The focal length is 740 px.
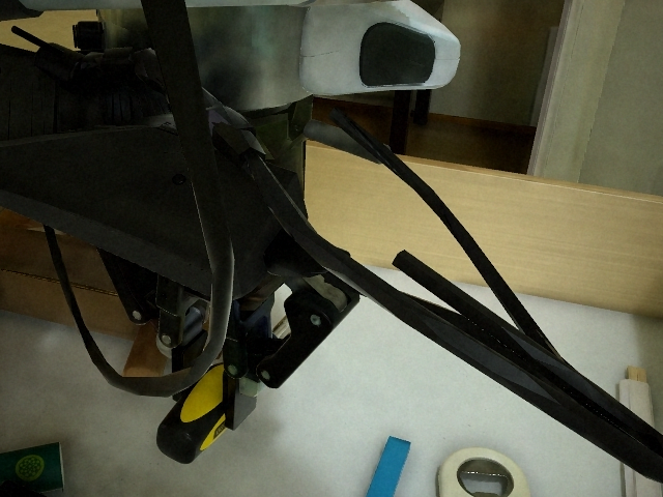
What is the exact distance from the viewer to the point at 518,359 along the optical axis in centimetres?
18.6

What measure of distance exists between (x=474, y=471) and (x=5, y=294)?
12.99 inches

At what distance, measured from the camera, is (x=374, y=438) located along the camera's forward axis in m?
0.442

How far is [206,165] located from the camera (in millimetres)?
100

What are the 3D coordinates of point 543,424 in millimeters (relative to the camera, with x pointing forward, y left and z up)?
(462, -132, -110)

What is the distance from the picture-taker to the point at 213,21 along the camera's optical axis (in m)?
0.234

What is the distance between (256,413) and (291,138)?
22.5 cm

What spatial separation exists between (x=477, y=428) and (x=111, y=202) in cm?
31.6

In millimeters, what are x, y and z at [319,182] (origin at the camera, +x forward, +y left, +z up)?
(578, 9, 51)

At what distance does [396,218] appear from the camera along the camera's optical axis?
57.8 centimetres

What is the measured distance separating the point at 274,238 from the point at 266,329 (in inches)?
6.16

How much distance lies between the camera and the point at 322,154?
1.855ft

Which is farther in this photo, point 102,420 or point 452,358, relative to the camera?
point 452,358

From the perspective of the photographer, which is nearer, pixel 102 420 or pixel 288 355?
pixel 288 355

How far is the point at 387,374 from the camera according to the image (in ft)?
1.615

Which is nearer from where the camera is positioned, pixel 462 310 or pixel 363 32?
pixel 462 310

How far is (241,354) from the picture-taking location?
33.8 cm
